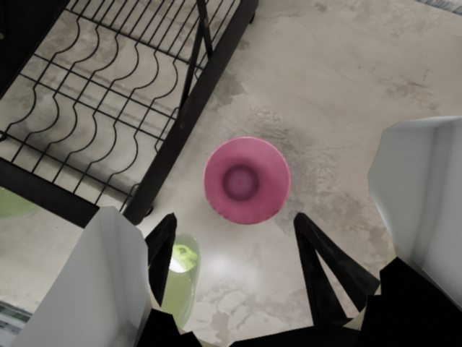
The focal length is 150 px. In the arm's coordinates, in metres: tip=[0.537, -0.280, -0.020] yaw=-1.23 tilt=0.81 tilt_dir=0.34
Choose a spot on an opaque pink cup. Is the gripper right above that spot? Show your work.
Opaque pink cup: pixel (251, 176)
Going straight down, the gripper lands at: (234, 206)
Error right in the picture ~ 0.028 m
Error up in the picture ~ 0.043 m
Picture right, in the arm's axes = (cos(yaw), sin(yaw)) = (cos(-1.23), sin(-1.23)) = (0.334, -0.942)
Picture up, in the arm's axes = (-sin(yaw), cos(yaw)) = (0.942, 0.334)
Move = error right * picture right + error up * picture up = 0.028 * (0.334, -0.942) + 0.043 * (0.942, 0.334) = (0.050, -0.012) m
New position = tip + move = (0.537, -0.280) + (0.050, -0.012) = (0.587, -0.292) m
Distance to move = sqrt(0.050**2 + (-0.012)**2) = 0.051 m
Lined up (within 0.02 m)? 0.051 >= 0.02, so no
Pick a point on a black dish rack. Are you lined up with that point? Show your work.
Black dish rack: pixel (14, 43)
Going straight down, the gripper lands at: (234, 206)
Error right in the picture ~ -0.314 m
Error up in the picture ~ 0.231 m
Picture right, in the arm's axes = (cos(yaw), sin(yaw)) = (cos(-1.23), sin(-1.23)) = (0.334, -0.942)
Picture up, in the arm's axes = (-sin(yaw), cos(yaw)) = (0.942, 0.334)
Move = error right * picture right + error up * picture up = -0.314 * (0.334, -0.942) + 0.231 * (0.942, 0.334) = (0.113, 0.373) m
New position = tip + move = (0.537, -0.280) + (0.113, 0.373) = (0.650, 0.093) m
Distance to move = sqrt(0.113**2 + 0.373**2) = 0.390 m
Lined up (within 0.02 m)? 0.390 >= 0.02, so no
